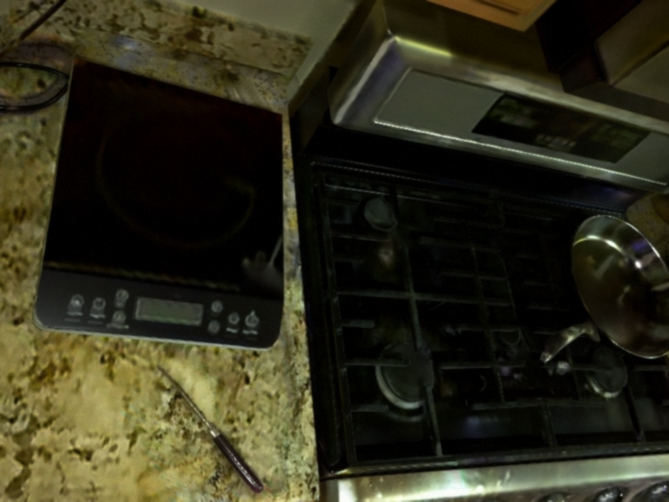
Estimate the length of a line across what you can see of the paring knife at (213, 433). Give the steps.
Physical size ~ 18.4 cm
Edges: (164, 372), (261, 492)
Size in the image = sqrt((261 - 164)**2 + (492 - 372)**2) = 154 px
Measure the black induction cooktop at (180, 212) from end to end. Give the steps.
Physical size ~ 29.0 cm
Edges: (51, 192), (283, 229)
Size in the image = sqrt((283 - 51)**2 + (229 - 192)**2) = 235 px
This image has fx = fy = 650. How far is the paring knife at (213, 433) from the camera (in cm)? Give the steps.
Distance from the camera = focal length * physical size / size in the image = 650 * 18.4 / 154 = 77.7 cm
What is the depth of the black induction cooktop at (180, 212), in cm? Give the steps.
Distance from the camera = focal length * physical size / size in the image = 650 * 29.0 / 235 = 80.2 cm
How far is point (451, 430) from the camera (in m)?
0.973
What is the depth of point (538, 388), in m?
1.087
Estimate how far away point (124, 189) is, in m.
0.791
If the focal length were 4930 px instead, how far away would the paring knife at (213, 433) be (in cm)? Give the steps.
Distance from the camera = focal length * physical size / size in the image = 4930 * 18.4 / 154 = 589.0 cm
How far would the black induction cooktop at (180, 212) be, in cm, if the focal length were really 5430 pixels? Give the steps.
Distance from the camera = focal length * physical size / size in the image = 5430 * 29.0 / 235 = 670.1 cm
